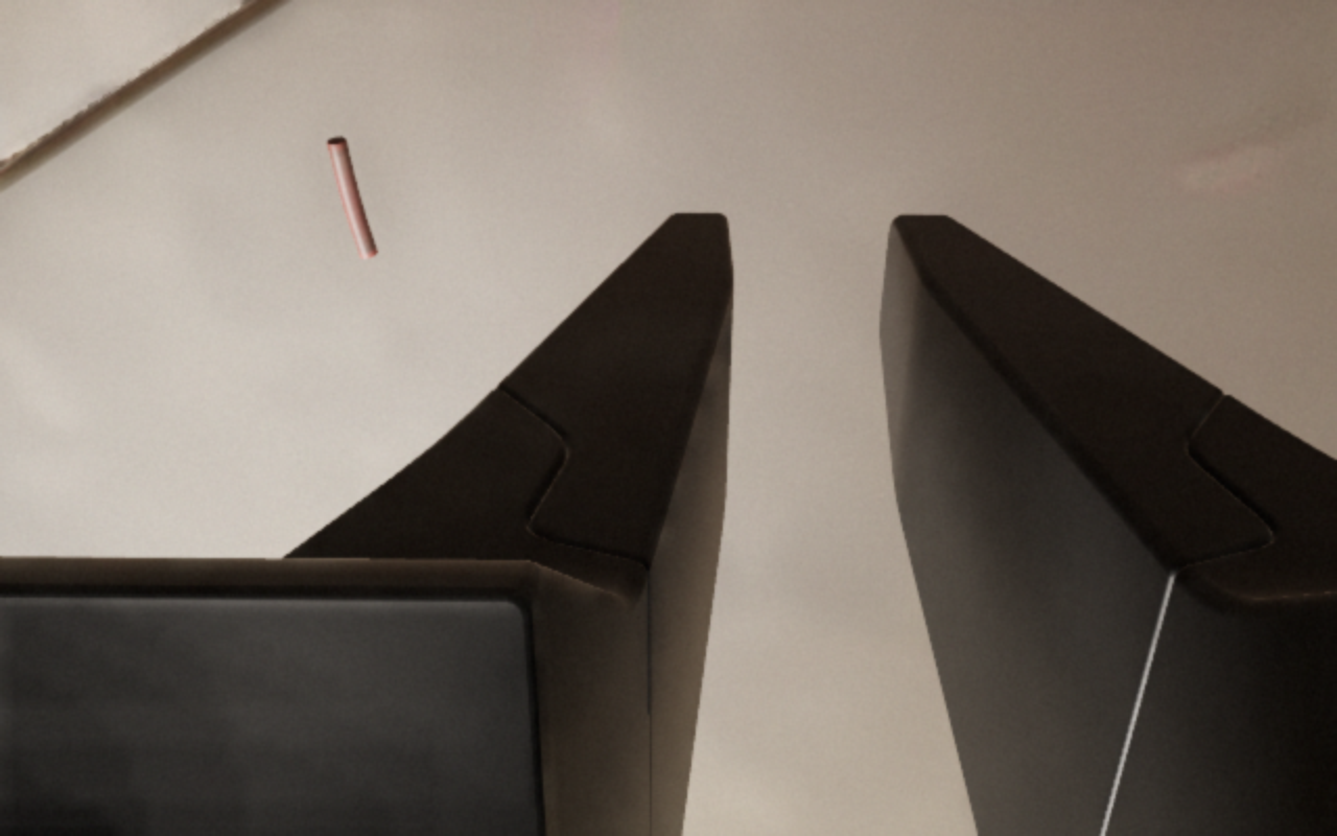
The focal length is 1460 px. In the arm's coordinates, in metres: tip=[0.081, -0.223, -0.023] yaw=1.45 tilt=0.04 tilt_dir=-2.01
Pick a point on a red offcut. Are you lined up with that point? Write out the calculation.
Red offcut: pixel (356, 214)
Spot straight below the gripper: (784, 26)
Error right in the image ~ -0.048 m
Error up in the image ~ -0.021 m
Image right, in the arm's axes = (cos(yaw), sin(yaw)) = (cos(1.45), sin(1.45)) = (0.121, 0.993)
Image up, in the arm's axes = (-sin(yaw), cos(yaw)) = (-0.993, 0.121)
Move = error right * image right + error up * image up = -0.048 * (0.121, 0.993) + (-0.021) * (-0.993, 0.121) = (0.015, -0.050) m
Target = tip + move = (0.081, -0.223) + (0.015, -0.050) = (0.096, -0.273) m
Distance to move = sqrt(0.015**2 + (-0.050)**2) = 0.052 m
Lined up (within 0.02 m)? 0.052 >= 0.02, so no
